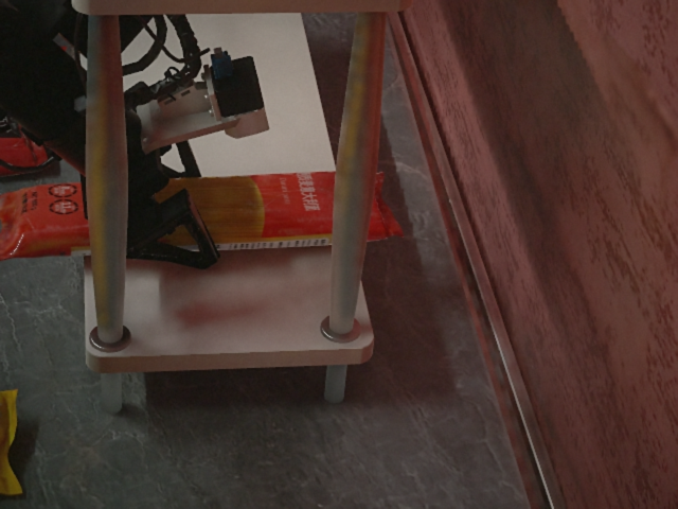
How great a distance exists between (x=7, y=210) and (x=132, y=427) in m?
0.190

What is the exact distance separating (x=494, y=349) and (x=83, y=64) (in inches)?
16.84

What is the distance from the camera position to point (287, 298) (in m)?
1.144

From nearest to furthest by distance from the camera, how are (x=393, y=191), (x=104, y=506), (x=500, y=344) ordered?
(x=104, y=506), (x=500, y=344), (x=393, y=191)

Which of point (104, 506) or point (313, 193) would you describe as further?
point (313, 193)

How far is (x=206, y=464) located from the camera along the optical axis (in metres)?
1.102

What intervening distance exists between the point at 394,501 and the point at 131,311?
0.739 feet

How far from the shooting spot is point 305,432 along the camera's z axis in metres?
1.133

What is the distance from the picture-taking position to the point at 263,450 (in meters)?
1.117

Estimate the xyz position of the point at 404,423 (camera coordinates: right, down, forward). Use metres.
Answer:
(0.047, 0.121, 1.147)

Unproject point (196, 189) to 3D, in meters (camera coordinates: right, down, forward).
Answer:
(-0.106, -0.048, 1.188)

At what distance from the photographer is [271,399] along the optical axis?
3.795 ft

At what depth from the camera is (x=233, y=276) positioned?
115.9 centimetres

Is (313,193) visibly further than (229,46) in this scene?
No

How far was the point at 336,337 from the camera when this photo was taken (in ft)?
3.644

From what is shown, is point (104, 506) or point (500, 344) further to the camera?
point (500, 344)

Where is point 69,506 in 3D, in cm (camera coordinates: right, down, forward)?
(-17.9, 16.7, 106.4)

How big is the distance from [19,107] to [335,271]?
0.771 feet

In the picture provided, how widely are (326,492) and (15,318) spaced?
0.285m

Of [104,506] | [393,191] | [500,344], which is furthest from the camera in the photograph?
[393,191]

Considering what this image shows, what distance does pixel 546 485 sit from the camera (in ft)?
3.708

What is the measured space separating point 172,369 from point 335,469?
0.432 ft

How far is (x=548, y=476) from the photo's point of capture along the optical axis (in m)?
1.137
